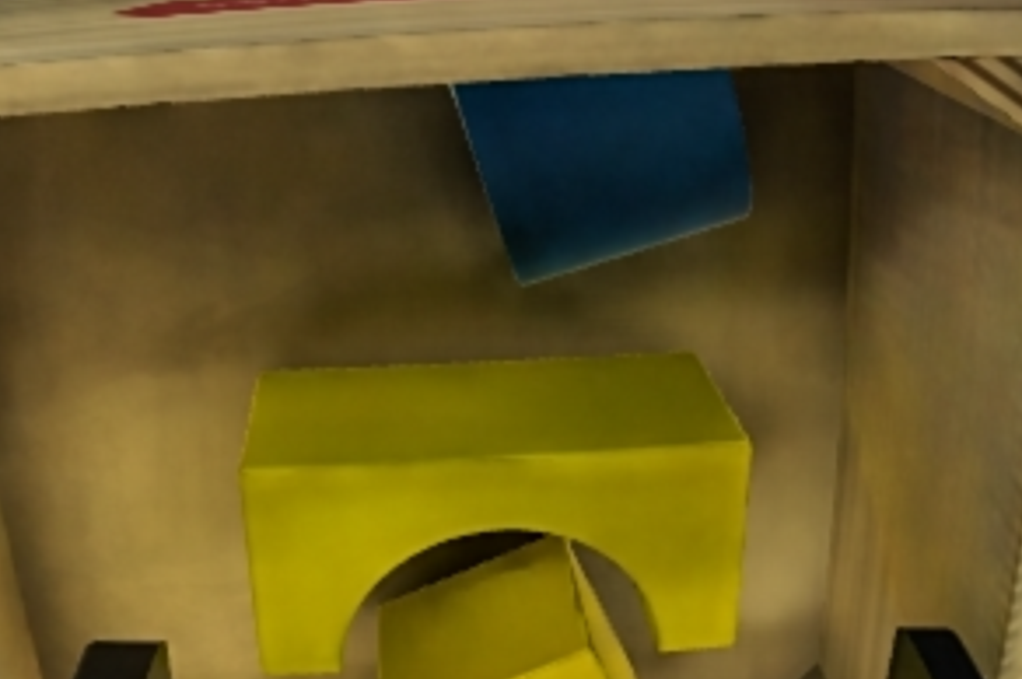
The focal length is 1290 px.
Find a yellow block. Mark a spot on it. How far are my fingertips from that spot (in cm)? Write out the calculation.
Where the fingertips would meet: at (532, 678), depth ~ 13.2 cm
Yellow block: at (540, 442), depth ~ 14.9 cm
Forward = object depth - fingertip depth = 14.9 - 13.2 = 1.7 cm
Right of the fingertips ~ 0.2 cm
Down from the fingertips ~ -2.3 cm
Total distance = sqrt(forward**2 + right**2 + down**2) = sqrt(1.7**2 + 0.2**2 + (-2.3)**2) = 2.9 cm
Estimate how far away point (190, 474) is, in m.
0.177
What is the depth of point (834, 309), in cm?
17.6
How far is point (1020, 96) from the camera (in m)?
0.108
